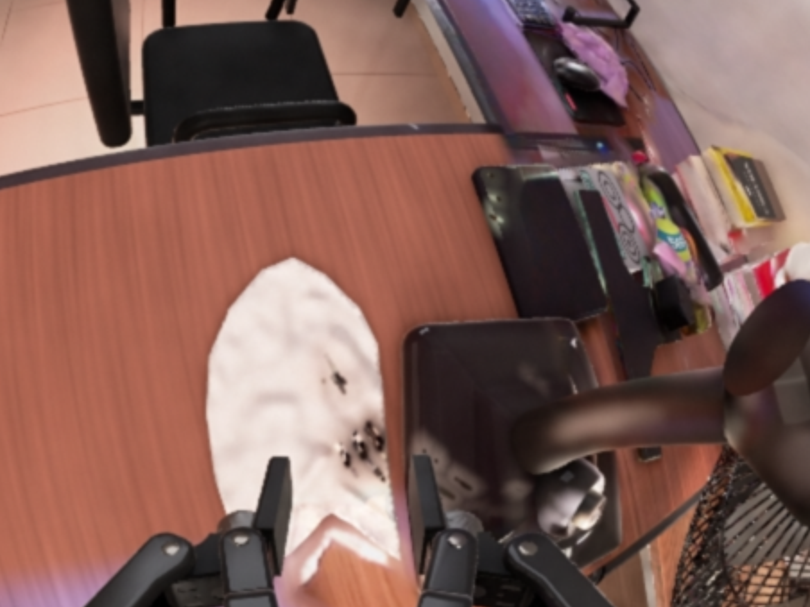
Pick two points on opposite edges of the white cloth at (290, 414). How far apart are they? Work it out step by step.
Physical span ≈ 19.2 cm
Edge pixels: (208, 423), (383, 405)
Span in pixels = √((383 - 208)² + (423 - 405)²) = 176 px
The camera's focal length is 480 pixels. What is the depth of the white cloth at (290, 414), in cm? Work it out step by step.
Depth = focal length · physical span / span in pixels = 480 · 19.2 / 176 = 52.4 cm
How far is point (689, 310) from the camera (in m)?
0.637
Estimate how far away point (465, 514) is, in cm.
12.5
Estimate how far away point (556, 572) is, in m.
0.096
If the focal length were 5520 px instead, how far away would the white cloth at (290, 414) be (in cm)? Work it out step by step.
Depth = focal length · physical span / span in pixels = 5520 · 19.2 / 176 = 602.2 cm
